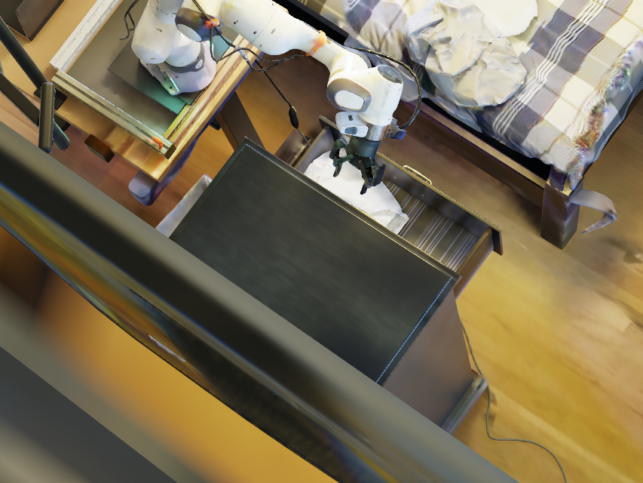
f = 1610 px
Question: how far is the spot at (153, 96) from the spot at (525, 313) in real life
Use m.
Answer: 1.4

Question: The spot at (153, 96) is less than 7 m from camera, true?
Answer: yep

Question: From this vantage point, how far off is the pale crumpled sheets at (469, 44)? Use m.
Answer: 4.6

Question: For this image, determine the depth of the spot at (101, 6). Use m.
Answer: 4.6

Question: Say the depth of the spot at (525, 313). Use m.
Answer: 5.1

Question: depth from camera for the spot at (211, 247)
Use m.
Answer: 4.1

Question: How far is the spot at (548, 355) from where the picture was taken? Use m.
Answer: 5.1

